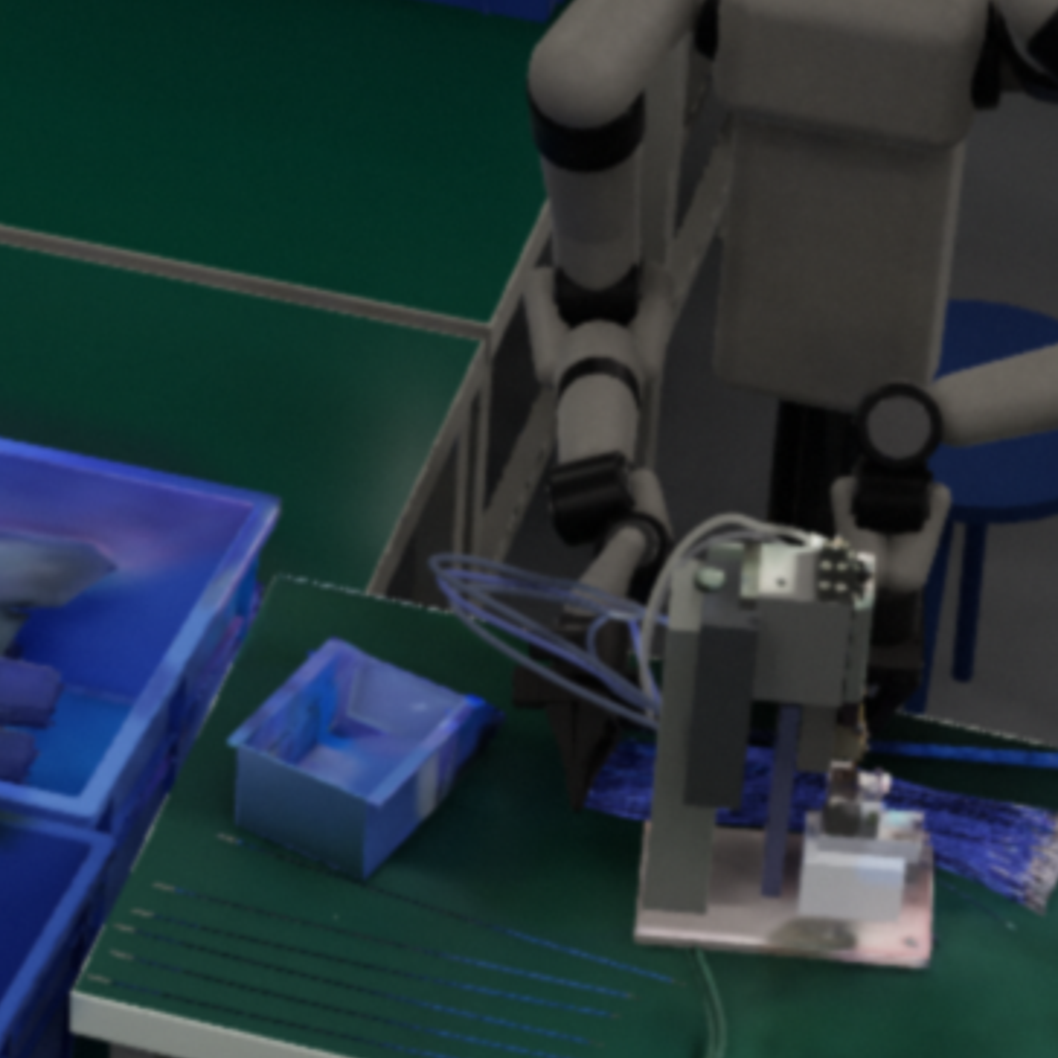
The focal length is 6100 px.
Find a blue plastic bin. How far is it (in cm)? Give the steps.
Position in the image: (353, 774)
Endpoints: (252, 714), (443, 799)
Size in pixels = sqrt((443 - 252)^2 + (799 - 714)^2) = 209 px
Real size ≈ 16.2 cm
Distance from the camera = focal length * real size / size in pixels = 6100 * 16.2 / 209 = 472.8 cm
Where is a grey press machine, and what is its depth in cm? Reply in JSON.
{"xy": [725, 617], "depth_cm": 425.9}
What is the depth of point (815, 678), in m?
4.30
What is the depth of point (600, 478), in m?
4.56
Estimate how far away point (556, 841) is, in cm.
452.8
